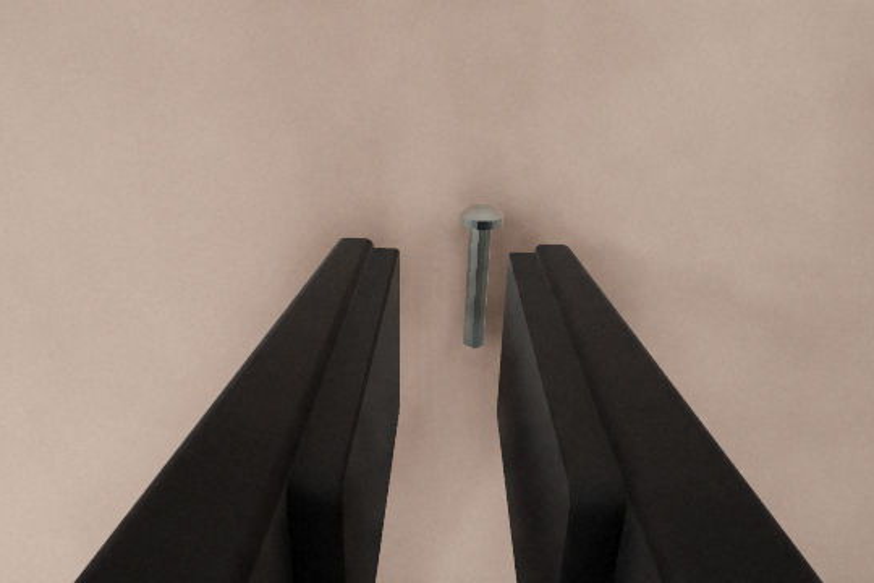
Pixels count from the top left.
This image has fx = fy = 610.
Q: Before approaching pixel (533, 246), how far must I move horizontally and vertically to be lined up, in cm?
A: 1.1 centimetres right, then 0.7 centimetres up
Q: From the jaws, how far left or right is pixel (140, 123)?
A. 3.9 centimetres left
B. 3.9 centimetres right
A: A. 3.9 centimetres left
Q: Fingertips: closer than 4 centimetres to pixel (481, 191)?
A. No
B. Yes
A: B. Yes
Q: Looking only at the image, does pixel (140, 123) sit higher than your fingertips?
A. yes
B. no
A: A. yes
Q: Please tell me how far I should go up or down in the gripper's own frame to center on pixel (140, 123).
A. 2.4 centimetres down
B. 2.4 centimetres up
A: B. 2.4 centimetres up
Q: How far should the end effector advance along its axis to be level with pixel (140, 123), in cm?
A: 1.2 centimetres
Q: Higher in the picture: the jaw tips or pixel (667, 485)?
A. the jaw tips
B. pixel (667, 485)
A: A. the jaw tips
